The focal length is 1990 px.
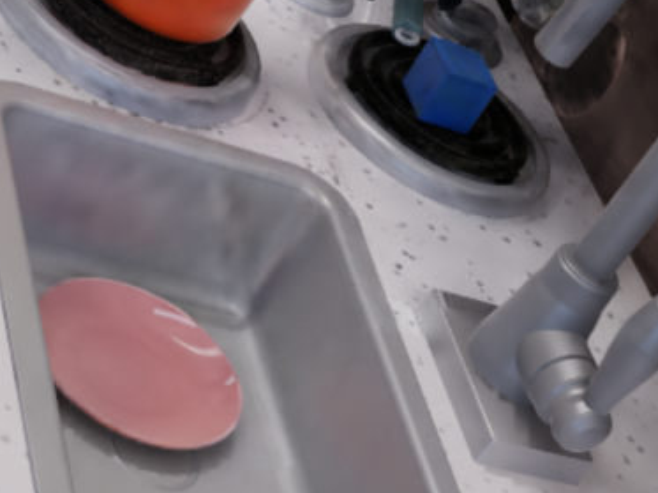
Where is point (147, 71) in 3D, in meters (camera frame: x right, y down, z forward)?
(-0.079, -0.076, 0.867)

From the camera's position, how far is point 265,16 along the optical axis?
994mm

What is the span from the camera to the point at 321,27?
3.337 ft

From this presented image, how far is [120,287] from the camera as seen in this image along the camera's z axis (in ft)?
2.822

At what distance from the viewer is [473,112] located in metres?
0.952

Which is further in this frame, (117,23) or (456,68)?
(456,68)

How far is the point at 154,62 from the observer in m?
0.866

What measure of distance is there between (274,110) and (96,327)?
0.488 feet

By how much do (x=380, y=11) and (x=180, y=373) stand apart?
29.8 cm

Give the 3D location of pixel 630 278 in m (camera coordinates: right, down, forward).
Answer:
(0.148, 0.016, 0.981)

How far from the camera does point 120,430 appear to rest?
30.92 inches

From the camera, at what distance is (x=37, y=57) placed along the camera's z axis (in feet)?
2.806

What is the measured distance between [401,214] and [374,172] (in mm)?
29

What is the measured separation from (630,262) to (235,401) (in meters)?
0.251

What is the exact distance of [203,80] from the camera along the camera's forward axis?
0.884 metres
